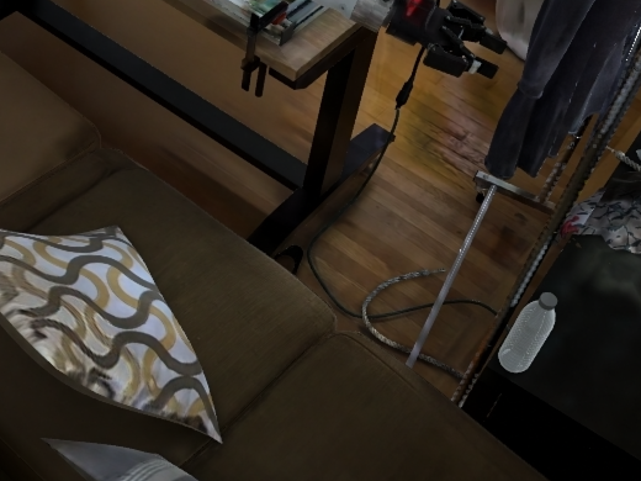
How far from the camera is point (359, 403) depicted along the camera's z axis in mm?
1693

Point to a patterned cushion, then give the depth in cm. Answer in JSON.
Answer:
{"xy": [116, 357], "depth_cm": 147.8}

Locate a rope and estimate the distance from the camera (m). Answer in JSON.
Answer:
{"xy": [381, 338], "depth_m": 2.353}

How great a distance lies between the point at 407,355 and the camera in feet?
7.687

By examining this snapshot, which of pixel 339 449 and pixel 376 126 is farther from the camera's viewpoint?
pixel 376 126

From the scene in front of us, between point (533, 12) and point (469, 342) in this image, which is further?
point (533, 12)

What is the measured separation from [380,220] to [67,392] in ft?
3.891

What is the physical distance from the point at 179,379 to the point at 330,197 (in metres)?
0.994

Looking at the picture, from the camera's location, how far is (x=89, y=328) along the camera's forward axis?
146.6 cm

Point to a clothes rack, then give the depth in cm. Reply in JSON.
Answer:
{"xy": [637, 72], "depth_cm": 137.6}

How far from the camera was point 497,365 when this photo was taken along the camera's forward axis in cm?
181.2

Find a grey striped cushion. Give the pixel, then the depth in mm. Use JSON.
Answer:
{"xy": [125, 474], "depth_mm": 1295}

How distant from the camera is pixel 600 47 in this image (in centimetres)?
174.8

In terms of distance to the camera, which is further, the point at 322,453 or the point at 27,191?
the point at 27,191

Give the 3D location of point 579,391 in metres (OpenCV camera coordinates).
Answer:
(0.477, 0.278, 1.805)

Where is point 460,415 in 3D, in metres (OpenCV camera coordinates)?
(0.248, 0.309, 1.730)

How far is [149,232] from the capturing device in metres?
1.839

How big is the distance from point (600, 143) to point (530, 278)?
341 mm

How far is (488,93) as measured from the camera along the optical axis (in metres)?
3.002

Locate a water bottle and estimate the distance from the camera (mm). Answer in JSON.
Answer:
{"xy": [530, 320], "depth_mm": 1690}

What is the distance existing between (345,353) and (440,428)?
0.214m

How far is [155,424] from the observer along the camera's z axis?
1615 mm
